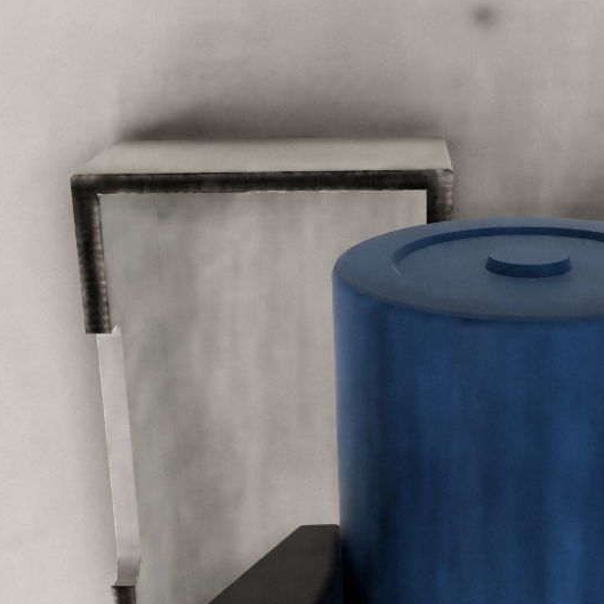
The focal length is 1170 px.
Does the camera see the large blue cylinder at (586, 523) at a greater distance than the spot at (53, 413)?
no
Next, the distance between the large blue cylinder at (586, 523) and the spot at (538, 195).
~6.4cm
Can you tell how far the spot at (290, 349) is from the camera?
~14.9cm
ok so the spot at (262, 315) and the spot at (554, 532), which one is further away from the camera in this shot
the spot at (262, 315)
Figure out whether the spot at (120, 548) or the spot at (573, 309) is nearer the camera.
the spot at (573, 309)
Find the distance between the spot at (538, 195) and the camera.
~14.1cm
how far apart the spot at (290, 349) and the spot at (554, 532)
~6.8cm
